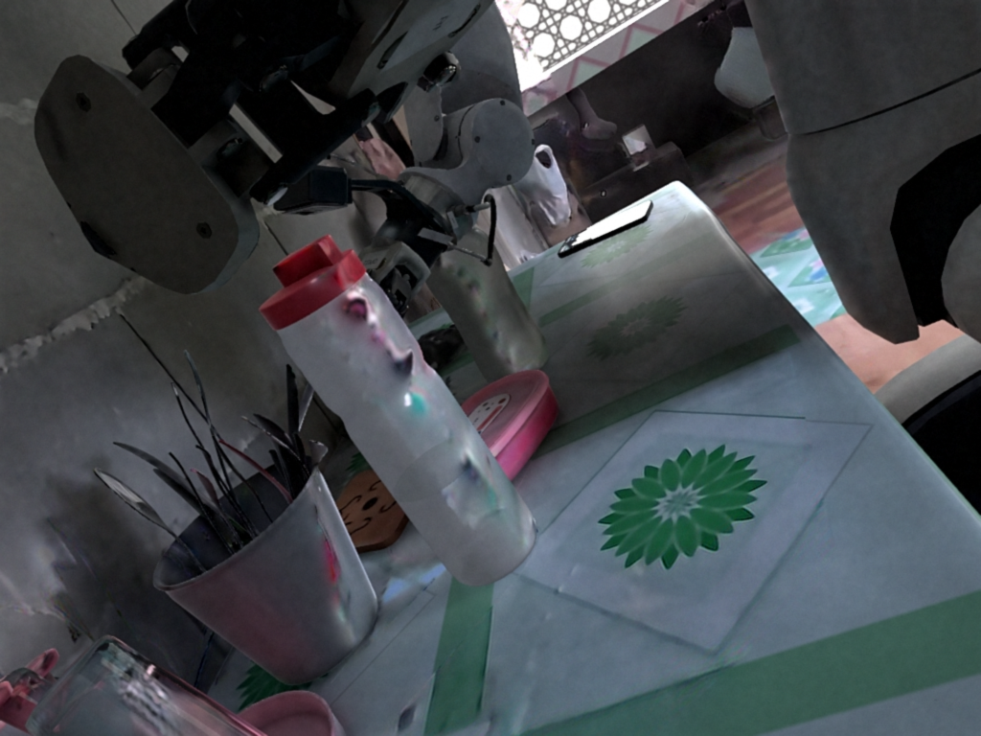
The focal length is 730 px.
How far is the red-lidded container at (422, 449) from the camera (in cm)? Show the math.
Physical size ≈ 23.4 cm
Edge pixels: (324, 305), (505, 576)
Apparent size = sqrt((505 - 324)^2 + (576 - 305)^2) = 326 px
Distance = focal length * physical size / apparent size = 730 * 23.4 / 326 = 52.4 cm
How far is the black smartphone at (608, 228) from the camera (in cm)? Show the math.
Physical size ≈ 16.7 cm
Edge pixels: (558, 251), (652, 209)
Apparent size = sqrt((652 - 558)^2 + (251 - 209)^2) = 103 px
Distance = focal length * physical size / apparent size = 730 * 16.7 / 103 = 118.4 cm
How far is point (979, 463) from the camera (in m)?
0.858
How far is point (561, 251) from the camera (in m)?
1.200
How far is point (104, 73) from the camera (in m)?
0.166
